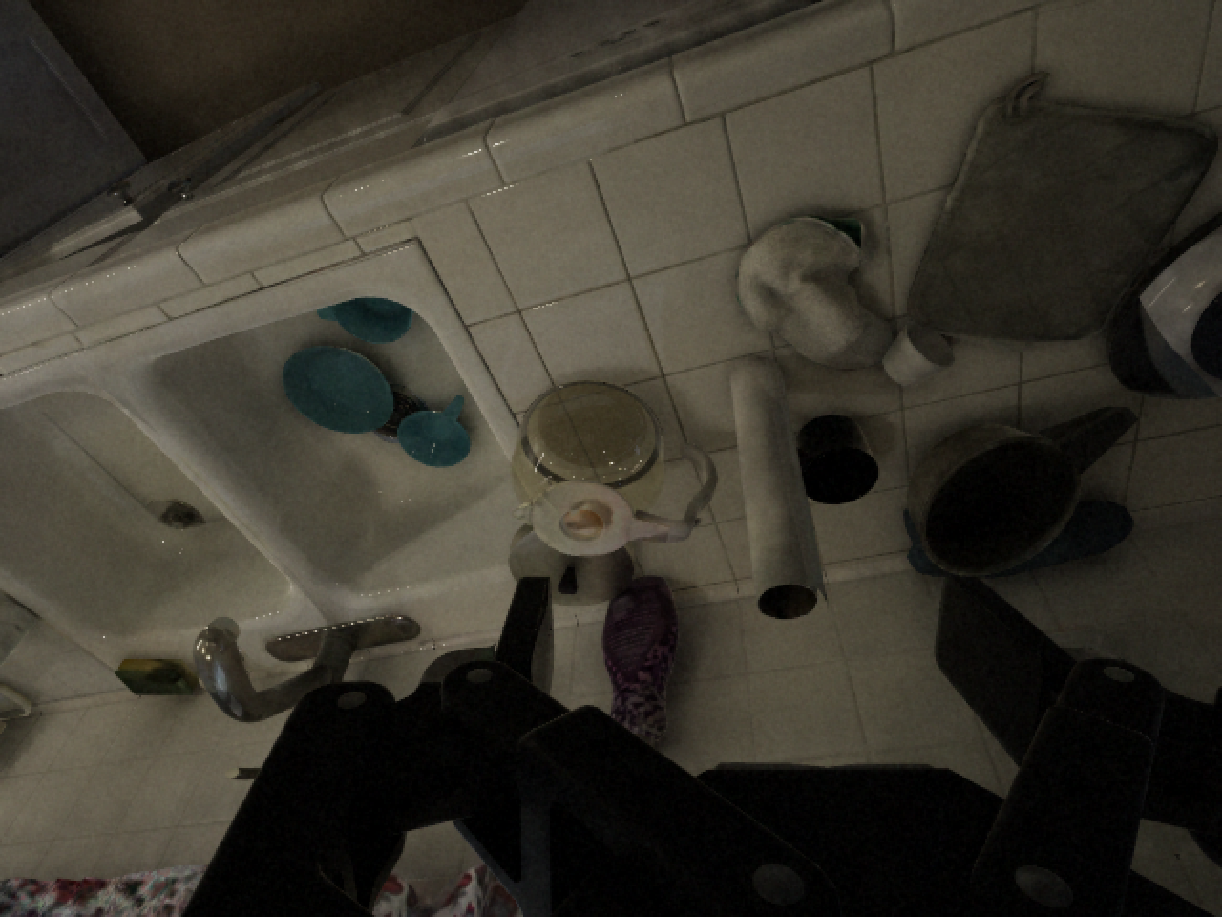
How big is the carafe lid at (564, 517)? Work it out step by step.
Real size: about 11.8 cm
Opposite edges: (514, 517), (641, 517)
Apparent size = 641 - 514 = 127 px
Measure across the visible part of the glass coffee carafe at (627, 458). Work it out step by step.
Real size: about 20.0 cm
Opposite edges: (519, 430), (717, 482)
Apparent size = sqrt((717 - 519)^2 + (482 - 430)^2) = 205 px
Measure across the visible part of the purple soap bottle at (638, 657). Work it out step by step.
Real size: about 9.2 cm
Opposite edges: (601, 652), (673, 662)
Apparent size = sqrt((673 - 601)^2 + (662 - 652)^2) = 73 px
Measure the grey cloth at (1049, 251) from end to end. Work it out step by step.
Real size: about 20.7 cm
Opposite edges: (1010, 349), (1108, 108)
Apparent size = sqrt((1108 - 1010)^2 + (349 - 108)^2) = 260 px
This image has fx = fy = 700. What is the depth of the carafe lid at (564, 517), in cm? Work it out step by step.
Depth = focal length * real size / apparent size = 700 * 11.8 / 127 = 65.0 cm
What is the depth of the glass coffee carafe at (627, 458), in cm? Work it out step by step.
Depth = focal length * real size / apparent size = 700 * 20.0 / 205 = 68.3 cm
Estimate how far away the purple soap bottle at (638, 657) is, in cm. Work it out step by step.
Depth = focal length * real size / apparent size = 700 * 9.2 / 73 = 88.2 cm
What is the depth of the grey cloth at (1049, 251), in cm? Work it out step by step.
Depth = focal length * real size / apparent size = 700 * 20.7 / 260 = 55.7 cm
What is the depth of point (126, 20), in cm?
133.7
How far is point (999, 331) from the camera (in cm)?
64.9
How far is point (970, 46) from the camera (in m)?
0.511
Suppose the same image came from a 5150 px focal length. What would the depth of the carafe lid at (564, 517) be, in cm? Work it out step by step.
Depth = focal length * real size / apparent size = 5150 * 11.8 / 127 = 478.5 cm
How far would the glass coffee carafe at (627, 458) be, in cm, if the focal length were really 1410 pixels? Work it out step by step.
Depth = focal length * real size / apparent size = 1410 * 20.0 / 205 = 137.6 cm
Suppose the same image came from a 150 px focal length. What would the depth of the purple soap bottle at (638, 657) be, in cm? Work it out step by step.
Depth = focal length * real size / apparent size = 150 * 9.2 / 73 = 18.9 cm
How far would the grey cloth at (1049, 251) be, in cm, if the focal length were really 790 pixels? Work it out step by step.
Depth = focal length * real size / apparent size = 790 * 20.7 / 260 = 62.9 cm
